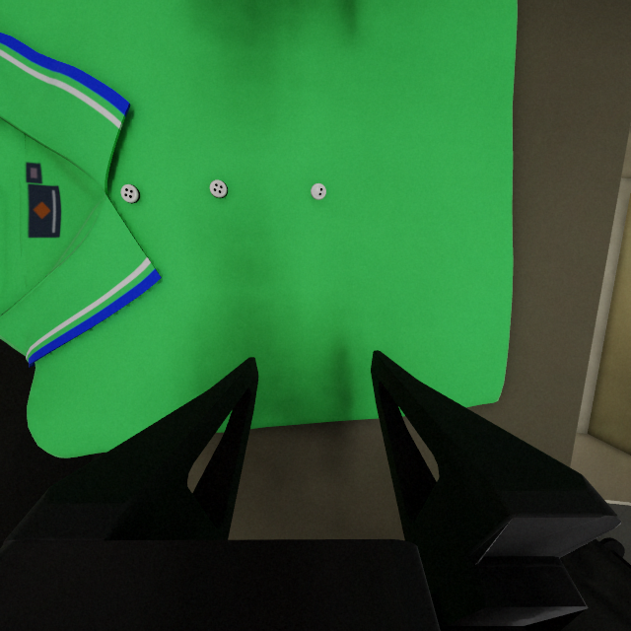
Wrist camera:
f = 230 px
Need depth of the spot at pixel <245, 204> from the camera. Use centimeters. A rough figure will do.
Around 15cm.
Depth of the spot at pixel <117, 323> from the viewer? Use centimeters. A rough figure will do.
Around 15cm.
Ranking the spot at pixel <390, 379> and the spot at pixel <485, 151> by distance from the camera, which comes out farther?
The spot at pixel <485, 151>.
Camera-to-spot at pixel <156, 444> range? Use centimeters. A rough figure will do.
Around 6cm.
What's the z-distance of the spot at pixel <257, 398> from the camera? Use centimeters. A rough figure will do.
Around 16cm.
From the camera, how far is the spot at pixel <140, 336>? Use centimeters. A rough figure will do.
Around 15cm.
